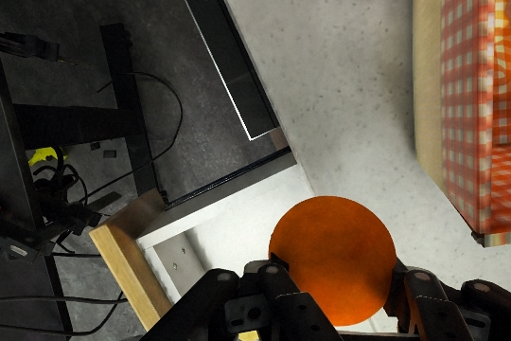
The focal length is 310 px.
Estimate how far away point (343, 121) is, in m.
0.226
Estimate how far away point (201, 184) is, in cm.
112.2
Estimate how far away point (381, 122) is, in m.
0.227
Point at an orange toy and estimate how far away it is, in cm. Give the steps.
Location: (358, 242)
Edge pixels: (292, 206), (385, 302)
Apparent size = sqrt((385 - 292)^2 + (302 - 206)^2) = 134 px
True size: about 5.5 cm
Distance from the camera = focal length * true size / apparent size = 310 * 5.5 / 134 = 12.7 cm
